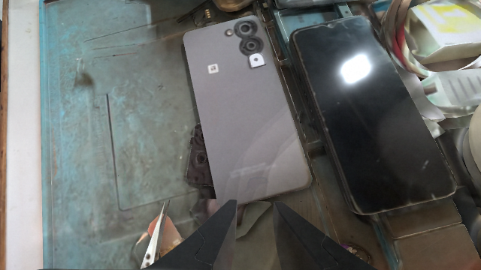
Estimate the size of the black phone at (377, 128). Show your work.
Real size ≈ 15.1 cm
Edge pixels: (338, 18), (405, 206)
Apparent size = √((405 − 338)² + (206 − 18)²) = 200 px
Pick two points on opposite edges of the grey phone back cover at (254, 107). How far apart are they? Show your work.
Real size ≈ 7.2 cm
Edge pixels: (200, 121), (286, 99)
Apparent size = √((286 − 200)² + (121 − 99)²) = 89 px
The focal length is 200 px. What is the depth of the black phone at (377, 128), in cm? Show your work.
Depth = focal length × real size / apparent size = 200 × 15.1 / 200 = 15.1 cm
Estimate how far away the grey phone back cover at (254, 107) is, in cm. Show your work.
Depth = focal length × real size / apparent size = 200 × 7.2 / 89 = 16.2 cm
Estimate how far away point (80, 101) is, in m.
0.183
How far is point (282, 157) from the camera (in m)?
0.154
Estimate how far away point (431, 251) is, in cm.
13.2
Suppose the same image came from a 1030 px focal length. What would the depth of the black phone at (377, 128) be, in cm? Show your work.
Depth = focal length × real size / apparent size = 1030 × 15.1 / 200 = 77.8 cm
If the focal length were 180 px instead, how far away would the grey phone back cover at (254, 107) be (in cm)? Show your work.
Depth = focal length × real size / apparent size = 180 × 7.2 / 89 = 14.6 cm
